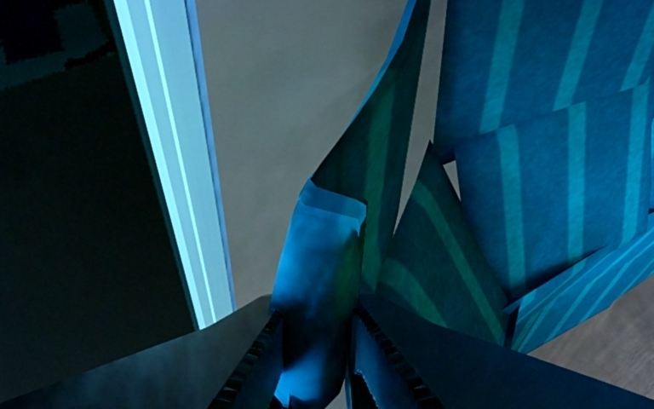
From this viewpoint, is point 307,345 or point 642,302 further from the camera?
point 642,302

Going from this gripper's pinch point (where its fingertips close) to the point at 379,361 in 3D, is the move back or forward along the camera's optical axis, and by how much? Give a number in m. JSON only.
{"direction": "back", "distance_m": 0.047}

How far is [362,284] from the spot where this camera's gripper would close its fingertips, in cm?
3.4

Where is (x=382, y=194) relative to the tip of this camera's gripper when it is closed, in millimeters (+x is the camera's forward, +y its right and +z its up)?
(21, 13, 24)

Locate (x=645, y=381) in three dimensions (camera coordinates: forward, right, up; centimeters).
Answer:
(71.7, 34.4, -19.0)

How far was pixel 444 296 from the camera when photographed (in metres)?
0.190

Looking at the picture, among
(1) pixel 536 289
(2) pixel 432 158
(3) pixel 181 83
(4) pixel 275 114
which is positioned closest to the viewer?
(2) pixel 432 158

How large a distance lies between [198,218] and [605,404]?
534mm

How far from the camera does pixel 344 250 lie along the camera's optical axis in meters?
0.096

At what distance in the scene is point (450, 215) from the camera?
0.652 feet

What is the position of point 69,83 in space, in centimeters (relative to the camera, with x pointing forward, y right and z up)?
(46.1, -17.8, 8.4)

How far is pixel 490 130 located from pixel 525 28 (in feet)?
0.114

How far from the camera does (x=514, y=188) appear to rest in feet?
0.690

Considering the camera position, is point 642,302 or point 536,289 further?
point 642,302

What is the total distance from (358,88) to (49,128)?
0.228m

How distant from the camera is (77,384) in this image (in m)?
0.058

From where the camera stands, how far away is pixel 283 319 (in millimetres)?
96

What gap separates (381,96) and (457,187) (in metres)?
0.633

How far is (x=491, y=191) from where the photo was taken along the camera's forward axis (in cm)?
20.6

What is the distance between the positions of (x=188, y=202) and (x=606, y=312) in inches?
18.62

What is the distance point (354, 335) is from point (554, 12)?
0.112 metres

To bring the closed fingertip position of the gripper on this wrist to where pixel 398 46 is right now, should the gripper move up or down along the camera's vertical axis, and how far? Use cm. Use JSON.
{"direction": "up", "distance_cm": 5.0}

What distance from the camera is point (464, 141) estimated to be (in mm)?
194

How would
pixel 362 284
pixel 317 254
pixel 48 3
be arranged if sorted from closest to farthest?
pixel 317 254, pixel 362 284, pixel 48 3

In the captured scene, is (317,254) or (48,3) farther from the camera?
(48,3)

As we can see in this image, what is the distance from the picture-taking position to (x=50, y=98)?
0.462m

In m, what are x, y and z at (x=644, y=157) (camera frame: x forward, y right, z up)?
(0.233, 0.111, 0.017)
